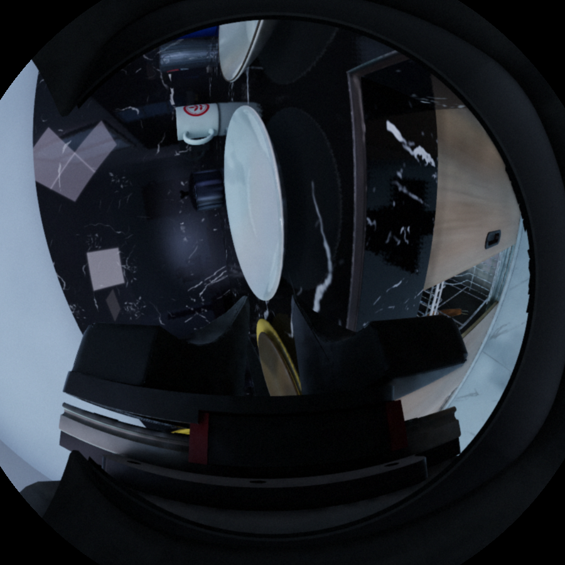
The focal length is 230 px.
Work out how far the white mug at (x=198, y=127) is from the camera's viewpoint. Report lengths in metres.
Around 0.420 m.
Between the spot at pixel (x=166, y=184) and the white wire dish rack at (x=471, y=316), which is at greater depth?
The spot at pixel (x=166, y=184).
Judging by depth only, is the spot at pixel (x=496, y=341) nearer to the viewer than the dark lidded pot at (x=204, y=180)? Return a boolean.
False
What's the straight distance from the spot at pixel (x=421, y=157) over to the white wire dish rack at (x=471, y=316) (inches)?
Around 22.3 in.
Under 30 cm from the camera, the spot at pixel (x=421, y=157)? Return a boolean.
True
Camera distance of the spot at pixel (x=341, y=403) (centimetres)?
Around 2.8 cm.
